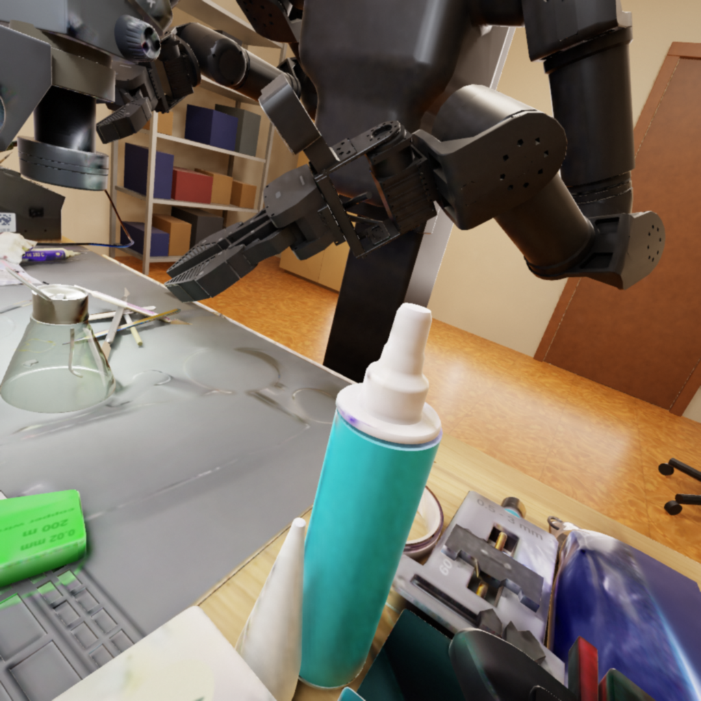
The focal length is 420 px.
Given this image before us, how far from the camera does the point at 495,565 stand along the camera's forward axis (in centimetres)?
26.8

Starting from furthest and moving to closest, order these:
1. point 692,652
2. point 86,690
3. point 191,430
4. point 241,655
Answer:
point 191,430
point 692,652
point 241,655
point 86,690

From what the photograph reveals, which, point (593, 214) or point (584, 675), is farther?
point (593, 214)

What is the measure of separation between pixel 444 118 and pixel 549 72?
8.74 inches

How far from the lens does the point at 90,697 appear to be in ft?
0.483

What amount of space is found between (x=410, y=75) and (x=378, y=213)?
0.253 meters

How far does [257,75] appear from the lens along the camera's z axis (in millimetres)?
831

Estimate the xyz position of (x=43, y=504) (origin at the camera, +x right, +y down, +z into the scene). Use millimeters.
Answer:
(-175, 88, 240)

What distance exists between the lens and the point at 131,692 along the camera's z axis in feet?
0.496

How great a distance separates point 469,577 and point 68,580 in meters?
0.227

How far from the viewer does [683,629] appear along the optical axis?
0.242m

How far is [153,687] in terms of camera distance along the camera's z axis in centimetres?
15.4

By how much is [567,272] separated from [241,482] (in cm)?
42.4

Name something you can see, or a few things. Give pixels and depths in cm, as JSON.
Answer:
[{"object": "glass alcohol dispenser bottle", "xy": [50, 357], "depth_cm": 32.2}, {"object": "white plastic nozzle", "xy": [282, 650], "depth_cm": 17.8}, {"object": "teal glue bottle", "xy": [376, 530], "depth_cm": 16.6}]

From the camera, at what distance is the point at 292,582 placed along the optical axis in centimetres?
17.3

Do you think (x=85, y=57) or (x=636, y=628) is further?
(x=85, y=57)

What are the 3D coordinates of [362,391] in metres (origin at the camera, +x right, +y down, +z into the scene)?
(0.005, 0.016, 0.168)

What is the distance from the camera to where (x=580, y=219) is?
18.26 inches
